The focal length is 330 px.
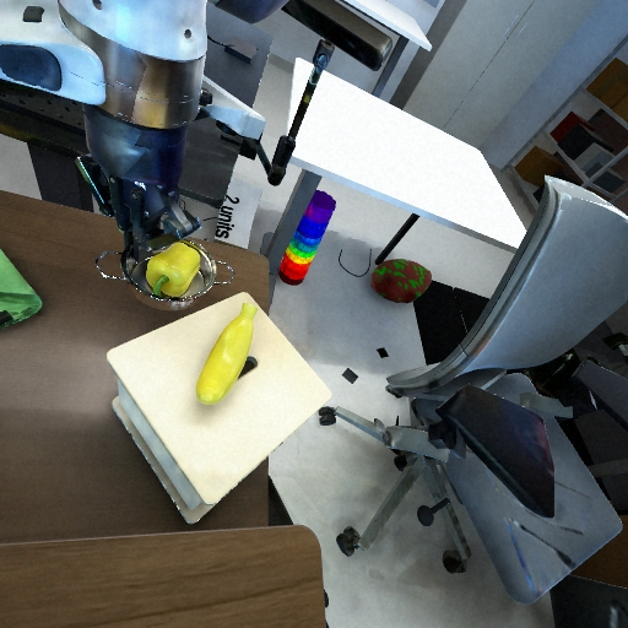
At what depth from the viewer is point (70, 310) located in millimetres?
383

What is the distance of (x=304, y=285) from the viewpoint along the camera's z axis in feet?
5.08

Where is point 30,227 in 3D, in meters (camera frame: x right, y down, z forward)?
(-0.362, -0.110, 0.419)

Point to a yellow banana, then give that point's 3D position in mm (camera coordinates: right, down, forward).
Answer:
(226,345), at (-76, 27, 284)

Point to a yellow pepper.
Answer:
[183,264]

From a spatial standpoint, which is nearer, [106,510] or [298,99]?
[106,510]

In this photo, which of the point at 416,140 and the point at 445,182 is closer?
the point at 445,182

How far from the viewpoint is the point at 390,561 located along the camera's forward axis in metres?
1.03

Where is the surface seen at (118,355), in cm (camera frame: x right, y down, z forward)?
(-16.1, 3.4, 27.0)

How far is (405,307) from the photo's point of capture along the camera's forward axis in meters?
1.76

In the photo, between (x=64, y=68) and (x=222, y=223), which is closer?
(x=64, y=68)

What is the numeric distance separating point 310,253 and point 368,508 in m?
0.97

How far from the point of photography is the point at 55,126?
1.725ft

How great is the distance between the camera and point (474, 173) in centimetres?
118.1

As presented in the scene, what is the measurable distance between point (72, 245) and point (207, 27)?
98.0 cm

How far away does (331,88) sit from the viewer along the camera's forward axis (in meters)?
1.08

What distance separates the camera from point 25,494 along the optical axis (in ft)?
0.93

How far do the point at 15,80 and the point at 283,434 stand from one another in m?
0.31

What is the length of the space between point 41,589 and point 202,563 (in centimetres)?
8.2
